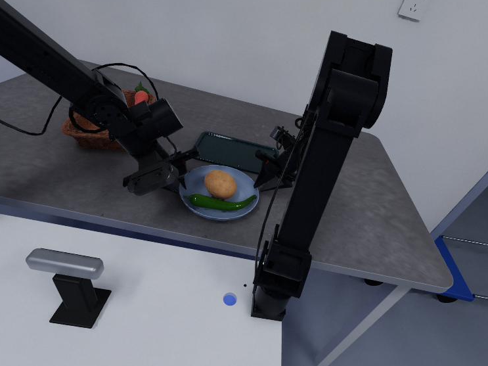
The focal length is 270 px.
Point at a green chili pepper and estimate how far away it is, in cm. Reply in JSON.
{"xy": [210, 204], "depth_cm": 61.8}
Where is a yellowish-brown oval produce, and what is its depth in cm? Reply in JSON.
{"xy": [215, 184], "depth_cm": 62.9}
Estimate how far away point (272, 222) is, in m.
0.66
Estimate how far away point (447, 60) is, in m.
1.03
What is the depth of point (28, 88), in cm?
86.5
